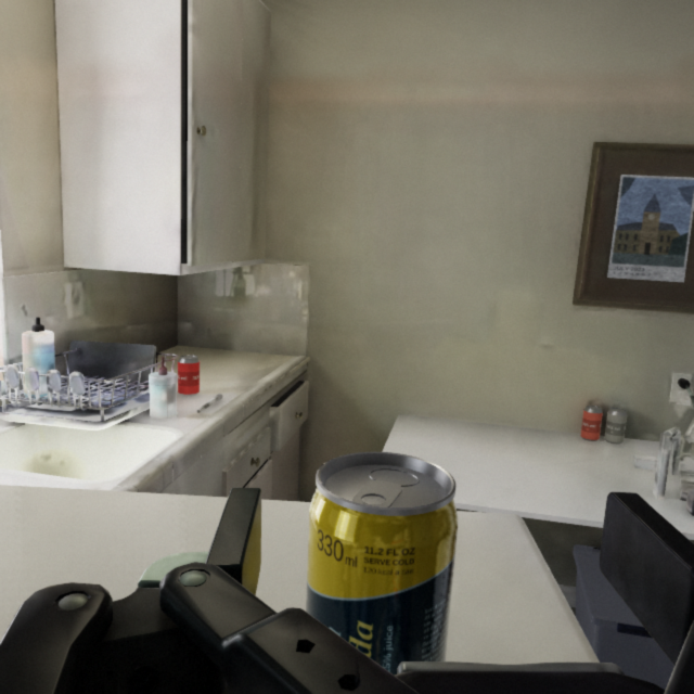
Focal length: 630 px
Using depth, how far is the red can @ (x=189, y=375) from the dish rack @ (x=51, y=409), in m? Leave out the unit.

0.39

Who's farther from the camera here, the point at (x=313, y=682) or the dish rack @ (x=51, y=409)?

dish rack @ (x=51, y=409)

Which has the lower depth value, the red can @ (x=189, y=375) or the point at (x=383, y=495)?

point at (x=383, y=495)

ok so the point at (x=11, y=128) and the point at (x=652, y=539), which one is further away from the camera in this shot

point at (x=11, y=128)

